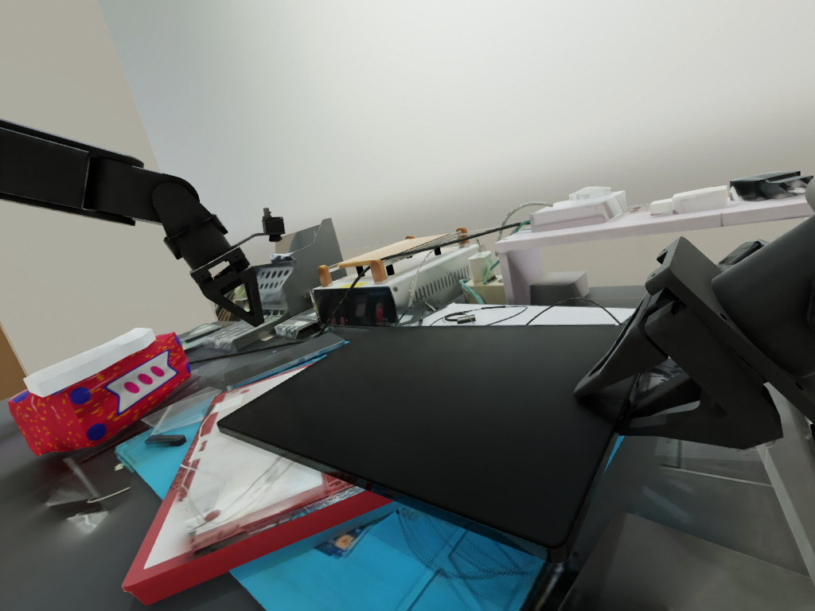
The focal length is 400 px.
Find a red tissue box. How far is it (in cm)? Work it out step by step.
Pixel: (68, 405)
Endpoints: (84, 352), (119, 431)
Span in the image = sqrt((119 - 84)^2 + (431 - 352)^2) = 86 px
True span ≈ 10.1 cm
Distance from the camera = focal length * true span / span in the image = 400 * 10.1 / 86 = 47.0 cm
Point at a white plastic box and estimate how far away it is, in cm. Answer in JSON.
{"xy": [577, 210], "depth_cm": 48.6}
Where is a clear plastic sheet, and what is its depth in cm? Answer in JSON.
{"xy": [185, 409], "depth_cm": 49.5}
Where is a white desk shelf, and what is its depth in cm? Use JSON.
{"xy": [512, 260], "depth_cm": 53.9}
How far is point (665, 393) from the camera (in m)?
0.241
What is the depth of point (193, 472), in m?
0.323
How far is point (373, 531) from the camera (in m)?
0.241
